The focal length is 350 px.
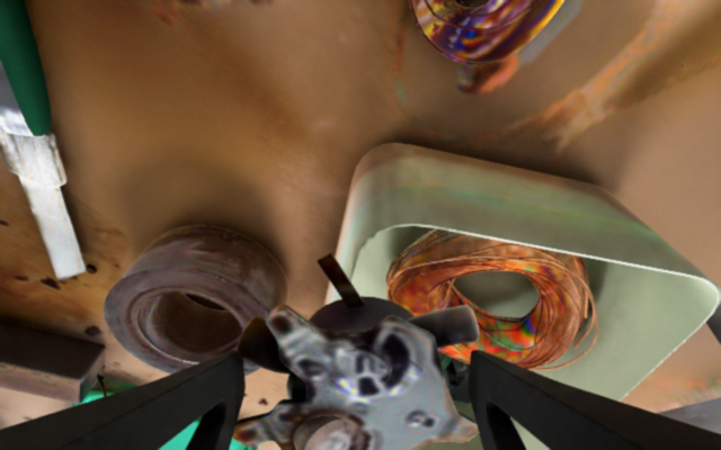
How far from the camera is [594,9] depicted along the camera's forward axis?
0.443ft

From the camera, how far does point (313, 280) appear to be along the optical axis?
211mm

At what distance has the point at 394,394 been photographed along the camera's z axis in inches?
3.76

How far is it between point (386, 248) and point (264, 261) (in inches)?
2.61

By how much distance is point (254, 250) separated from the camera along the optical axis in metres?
0.19

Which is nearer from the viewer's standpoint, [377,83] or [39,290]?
[377,83]

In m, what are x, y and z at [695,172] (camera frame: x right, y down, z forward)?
(0.162, -0.025, 0.171)

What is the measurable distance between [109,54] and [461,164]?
0.499 ft

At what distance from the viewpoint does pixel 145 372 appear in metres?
0.26

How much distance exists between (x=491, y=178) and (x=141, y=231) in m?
0.18

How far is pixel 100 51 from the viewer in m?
0.14

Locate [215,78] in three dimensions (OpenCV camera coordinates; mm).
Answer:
(-61, -62, 149)

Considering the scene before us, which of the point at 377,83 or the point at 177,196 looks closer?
the point at 377,83

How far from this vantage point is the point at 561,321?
0.18m

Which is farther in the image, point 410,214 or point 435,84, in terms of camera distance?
point 435,84

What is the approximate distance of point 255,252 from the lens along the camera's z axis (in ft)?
0.62

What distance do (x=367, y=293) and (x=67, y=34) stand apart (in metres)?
0.18
